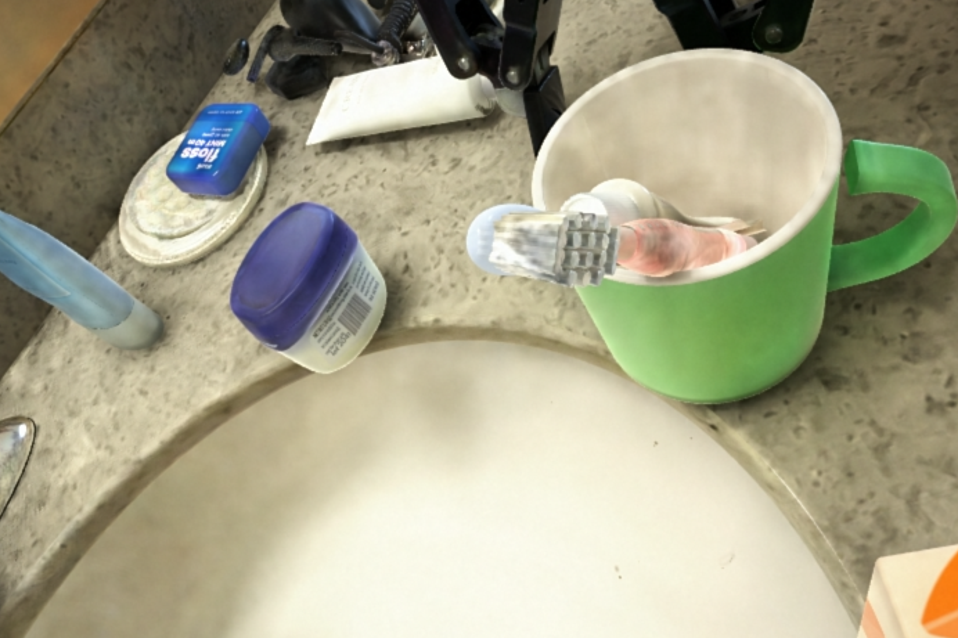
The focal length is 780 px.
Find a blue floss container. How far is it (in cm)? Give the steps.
Position in the image: (230, 148)
Opposite edges: (192, 193), (247, 103)
Size in pixels = sqrt((247 - 192)^2 + (193 - 103)^2) = 105 px
Physical size ≈ 5.5 cm
Distance from the camera = focal length * physical size / size in pixels = 780 * 5.5 / 105 = 40.9 cm
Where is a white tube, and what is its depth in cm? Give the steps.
Position in the image: (407, 97)
Opposite edges: (392, 66), (402, 128)
Size in pixels = sqrt((402 - 392)^2 + (128 - 66)^2) = 63 px
Physical size ≈ 3.0 cm
Distance from the camera = focal length * physical size / size in pixels = 780 * 3.0 / 63 = 37.1 cm
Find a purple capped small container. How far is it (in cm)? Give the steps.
Position in the image: (301, 266)
Opposite edges: (254, 242), (370, 338)
Size in pixels = sqrt((370 - 254)^2 + (338 - 242)^2) = 151 px
Physical size ≈ 6.0 cm
Distance from the camera = focal length * physical size / size in pixels = 780 * 6.0 / 151 = 31.0 cm
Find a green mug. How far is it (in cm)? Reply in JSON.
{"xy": [688, 157], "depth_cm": 25.0}
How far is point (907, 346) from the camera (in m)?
0.240
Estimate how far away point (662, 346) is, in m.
0.220
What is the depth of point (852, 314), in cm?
25.1
